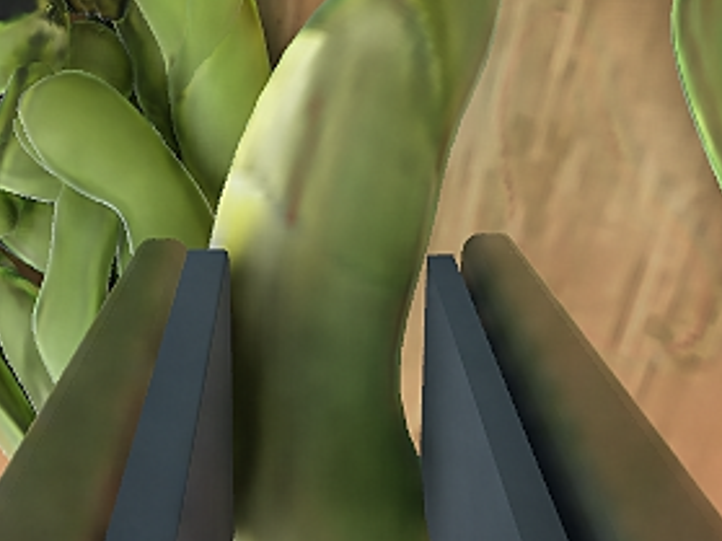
### Distance of the point at <451, 438> from the lens, in inches?
2.5 inches

### Distance of the point at <247, 311> from the lens, in inches?
2.9 inches

### Distance of the point at <19, 110> from the lens, in inches?
4.8 inches

### Distance of the point at <376, 425> from the lens, in inches?
3.0 inches

### Distance of the point at <135, 376> from the lens, in inches?
2.1 inches

### Distance of the point at <192, 68> from the lens, in inches?
4.9 inches

